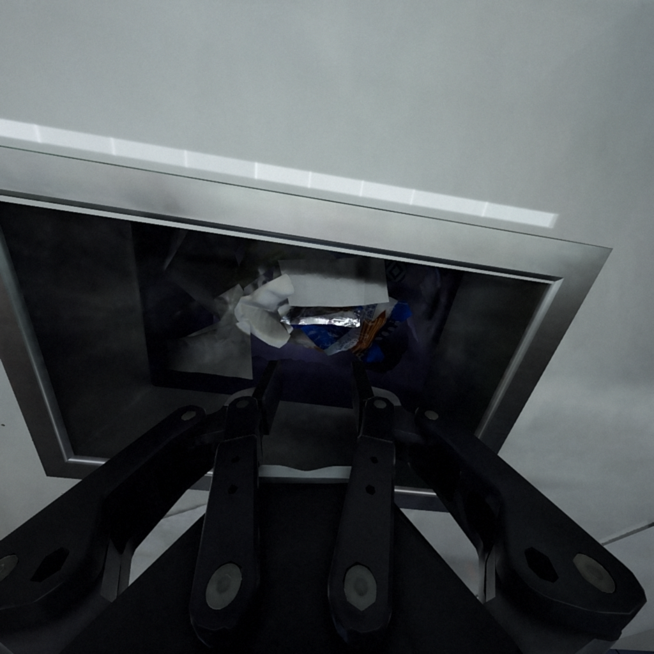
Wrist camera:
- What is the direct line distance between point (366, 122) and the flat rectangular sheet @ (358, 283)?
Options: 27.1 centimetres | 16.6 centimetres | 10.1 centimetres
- 16.6 centimetres
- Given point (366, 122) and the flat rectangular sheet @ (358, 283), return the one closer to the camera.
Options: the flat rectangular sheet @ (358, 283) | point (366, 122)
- point (366, 122)
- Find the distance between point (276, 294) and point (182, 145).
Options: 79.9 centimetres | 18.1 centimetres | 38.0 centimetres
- 18.1 centimetres
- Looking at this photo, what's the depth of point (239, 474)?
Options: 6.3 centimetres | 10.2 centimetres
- 6.3 centimetres
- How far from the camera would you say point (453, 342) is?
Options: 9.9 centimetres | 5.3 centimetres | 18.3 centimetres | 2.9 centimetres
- 18.3 centimetres
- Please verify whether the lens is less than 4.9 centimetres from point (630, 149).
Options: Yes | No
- No
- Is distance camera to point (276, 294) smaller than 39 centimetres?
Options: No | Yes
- Yes
